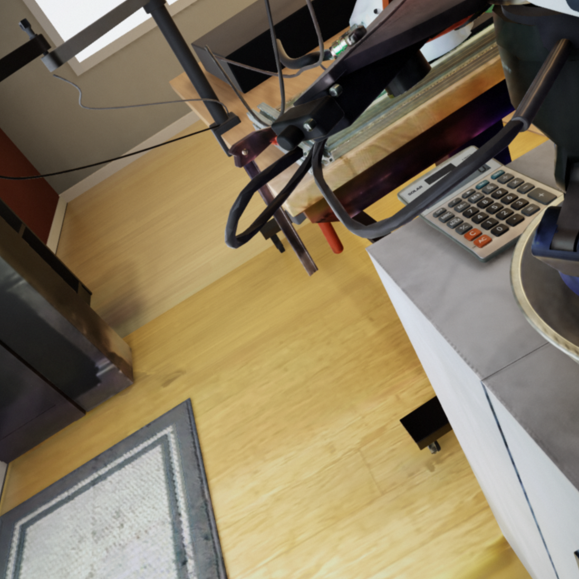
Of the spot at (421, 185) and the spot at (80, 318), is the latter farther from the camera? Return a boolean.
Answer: true
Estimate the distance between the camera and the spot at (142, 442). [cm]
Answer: 163.8 centimetres
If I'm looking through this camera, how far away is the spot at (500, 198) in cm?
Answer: 49.7 centimetres
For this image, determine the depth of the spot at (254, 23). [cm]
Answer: 121.3 centimetres
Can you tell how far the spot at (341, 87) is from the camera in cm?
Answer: 20.5 centimetres
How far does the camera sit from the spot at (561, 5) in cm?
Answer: 15.2 centimetres
